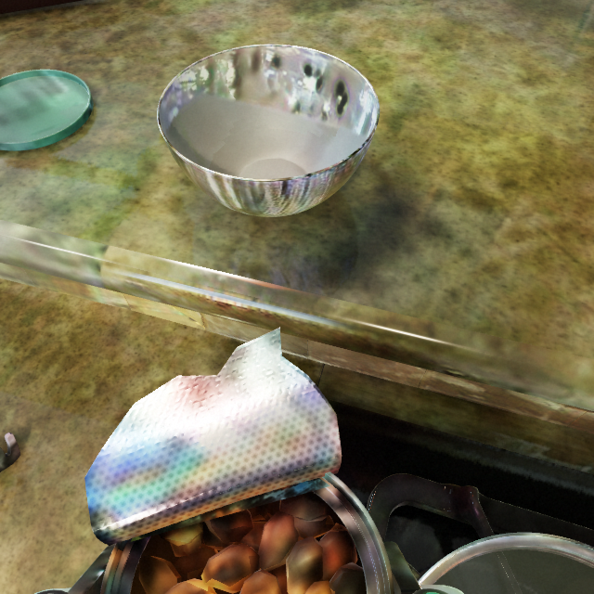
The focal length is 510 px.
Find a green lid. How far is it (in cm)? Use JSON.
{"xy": [64, 100], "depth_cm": 37.4}
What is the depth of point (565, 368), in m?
0.257
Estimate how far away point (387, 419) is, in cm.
41.2
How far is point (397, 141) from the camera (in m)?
0.353
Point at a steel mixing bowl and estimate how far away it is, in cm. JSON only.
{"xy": [309, 145], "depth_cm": 33.7}
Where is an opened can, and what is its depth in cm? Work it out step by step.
Location: (158, 471)
Edge pixels: (87, 496), (341, 460)
Apparent size = sqrt((341 - 87)^2 + (496 - 460)^2) = 257 px
True size ≈ 7.8 cm
Depth = focal length * true size / apparent size = 510 * 7.8 / 257 = 15.5 cm
